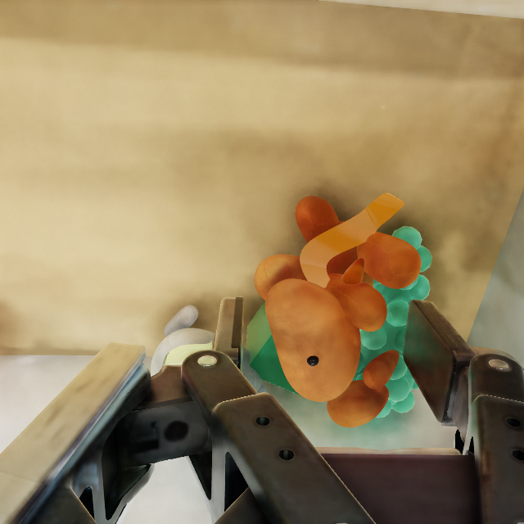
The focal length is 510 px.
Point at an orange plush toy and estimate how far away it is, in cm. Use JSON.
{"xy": [309, 293], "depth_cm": 14.7}
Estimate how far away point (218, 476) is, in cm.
9.8
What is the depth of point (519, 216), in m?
0.182
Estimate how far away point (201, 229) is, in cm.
20.0
